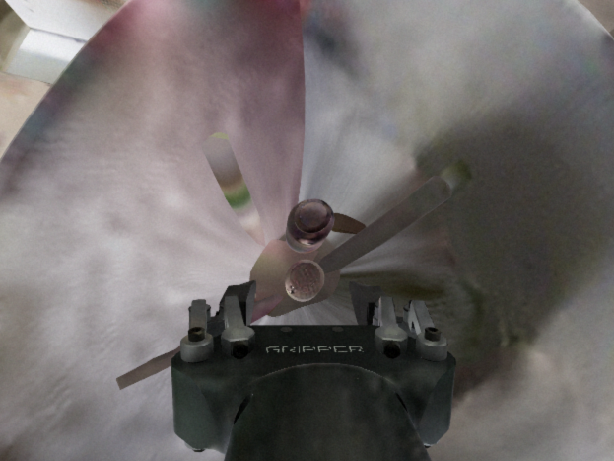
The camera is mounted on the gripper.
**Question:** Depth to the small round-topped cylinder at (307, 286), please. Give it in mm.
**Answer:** 220 mm

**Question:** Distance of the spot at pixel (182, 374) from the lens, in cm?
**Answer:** 10.7 cm

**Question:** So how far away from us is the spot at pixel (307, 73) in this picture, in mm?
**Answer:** 248 mm

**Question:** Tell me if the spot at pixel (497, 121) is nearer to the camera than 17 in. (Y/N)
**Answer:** Y

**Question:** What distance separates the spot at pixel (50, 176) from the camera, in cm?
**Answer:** 15.3 cm

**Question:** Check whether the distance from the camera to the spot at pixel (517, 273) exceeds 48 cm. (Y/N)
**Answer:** N

